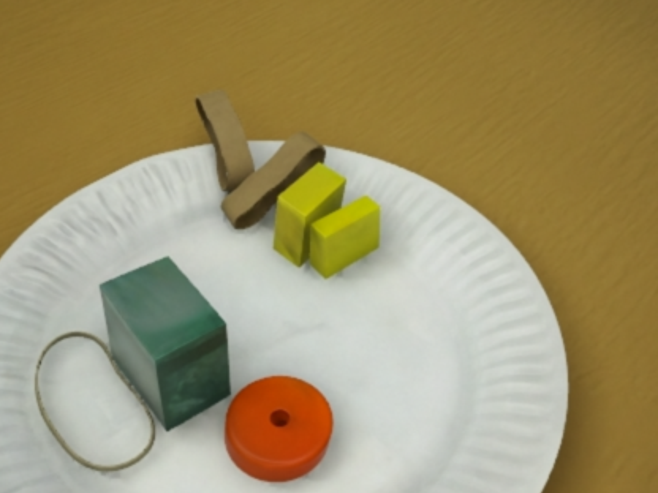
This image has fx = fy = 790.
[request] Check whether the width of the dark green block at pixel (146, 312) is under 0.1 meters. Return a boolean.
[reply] True
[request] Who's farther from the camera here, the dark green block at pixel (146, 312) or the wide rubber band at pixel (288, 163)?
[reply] The wide rubber band.
